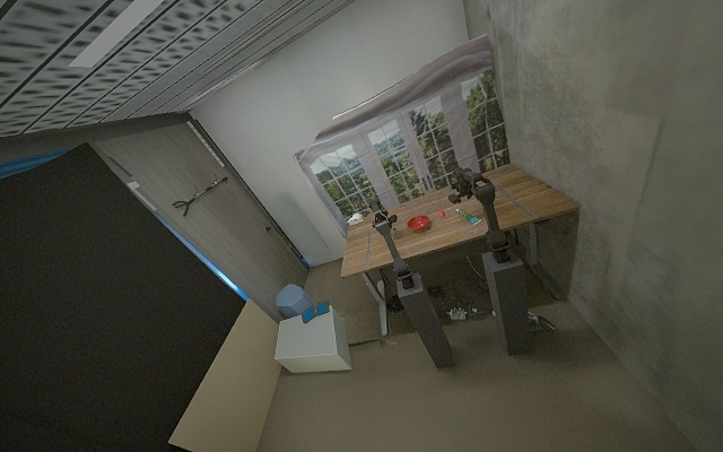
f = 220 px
I need to know: is the white rectangular box at (325, 347) over 4.5 meters from the camera? (yes/no)
Answer:
No.
Camera-to-surface at (304, 1) range? Reply in plain English.
Answer:
The estimated depth of the surface at (304, 1) from the camera is 1.36 meters.
is the surface at (493, 411) further away than 3 meters from cam
(yes/no)
Answer:
No.
Give the depth of the surface at (425, 340) relative to the camera. Reply in plain English.
Answer:
Relative to the camera, the surface at (425, 340) sits at a depth of 1.45 meters.
